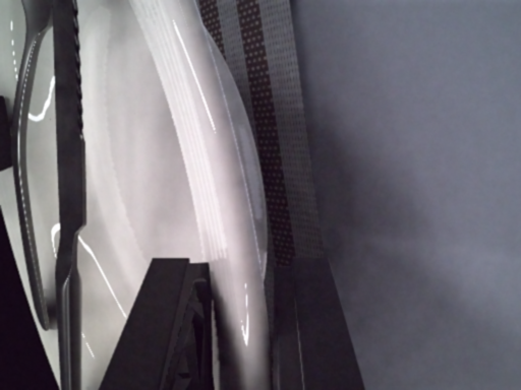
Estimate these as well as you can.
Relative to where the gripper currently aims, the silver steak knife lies 0.037 m left and 0.017 m up.
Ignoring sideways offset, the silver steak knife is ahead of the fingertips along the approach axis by 0.031 m.
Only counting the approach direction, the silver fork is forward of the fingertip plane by 0.073 m.
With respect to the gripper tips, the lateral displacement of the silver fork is 0.057 m left.
